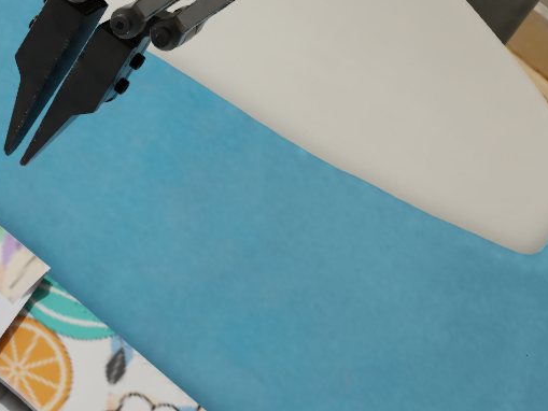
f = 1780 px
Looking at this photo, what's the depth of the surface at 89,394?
Roughly 26.8 inches
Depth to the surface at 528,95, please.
Roughly 33.2 inches
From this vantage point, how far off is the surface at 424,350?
Roughly 29.9 inches
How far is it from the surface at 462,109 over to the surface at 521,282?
Roughly 3.5 inches
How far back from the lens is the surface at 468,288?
Roughly 30.7 inches
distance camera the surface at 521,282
Roughly 31.2 inches
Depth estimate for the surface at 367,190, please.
Roughly 30.7 inches
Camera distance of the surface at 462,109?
Roughly 32.5 inches
